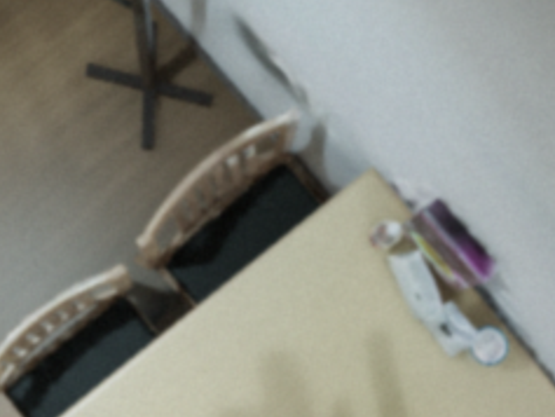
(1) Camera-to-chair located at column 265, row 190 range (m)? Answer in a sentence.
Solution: The estimated depth of the chair located at column 265, row 190 from the camera is 3.55 meters.
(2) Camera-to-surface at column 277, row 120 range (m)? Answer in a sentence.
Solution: The estimated depth of the surface at column 277, row 120 from the camera is 3.17 meters.
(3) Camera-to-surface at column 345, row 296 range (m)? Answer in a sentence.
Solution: The estimated depth of the surface at column 345, row 296 from the camera is 3.23 meters.
